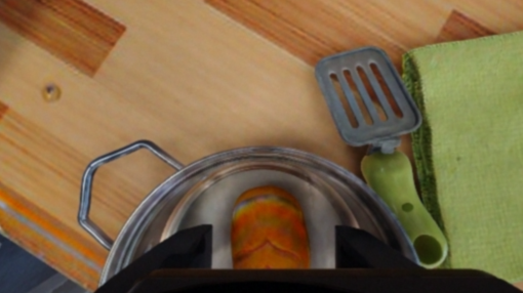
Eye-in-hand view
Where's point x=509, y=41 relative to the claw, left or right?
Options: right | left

right

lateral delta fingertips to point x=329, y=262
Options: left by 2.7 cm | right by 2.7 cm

right by 2.7 cm

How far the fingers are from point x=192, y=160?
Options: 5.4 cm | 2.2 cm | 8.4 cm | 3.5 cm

5.4 cm

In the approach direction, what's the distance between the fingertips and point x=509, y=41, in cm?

1.3 cm.

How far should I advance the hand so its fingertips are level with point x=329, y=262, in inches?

0.7 in.

